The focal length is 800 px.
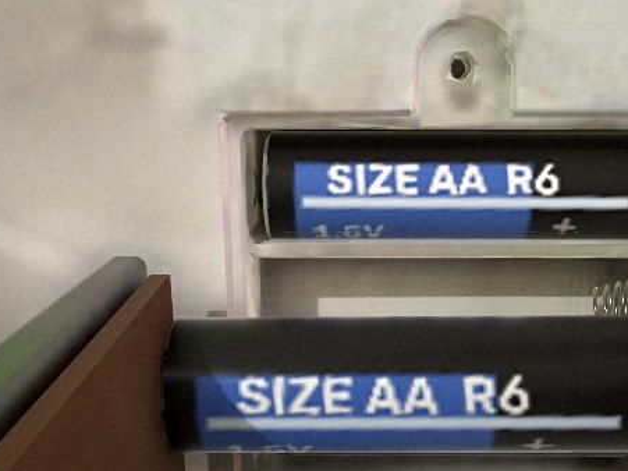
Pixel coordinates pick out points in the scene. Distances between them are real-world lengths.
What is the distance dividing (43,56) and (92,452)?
5.2 cm

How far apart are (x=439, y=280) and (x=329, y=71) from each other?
0.036m

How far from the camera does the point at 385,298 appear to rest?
114mm

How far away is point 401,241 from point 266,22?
1.22 inches

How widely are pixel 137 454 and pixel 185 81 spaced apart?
4.3cm

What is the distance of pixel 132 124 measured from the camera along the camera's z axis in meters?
0.095

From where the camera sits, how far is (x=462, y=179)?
98mm

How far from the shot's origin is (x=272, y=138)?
10.2 cm

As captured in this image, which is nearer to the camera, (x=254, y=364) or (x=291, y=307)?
(x=254, y=364)

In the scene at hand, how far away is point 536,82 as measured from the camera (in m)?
0.091

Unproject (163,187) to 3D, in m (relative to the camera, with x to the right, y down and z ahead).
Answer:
(-0.018, -0.006, 0.096)

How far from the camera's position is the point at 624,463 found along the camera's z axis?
10.8cm

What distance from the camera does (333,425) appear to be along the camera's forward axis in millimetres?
78

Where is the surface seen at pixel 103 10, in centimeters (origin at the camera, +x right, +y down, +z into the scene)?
(-2.3, -2.5, 9.3)

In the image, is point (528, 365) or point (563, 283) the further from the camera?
point (563, 283)

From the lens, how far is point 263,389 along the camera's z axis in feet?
0.255
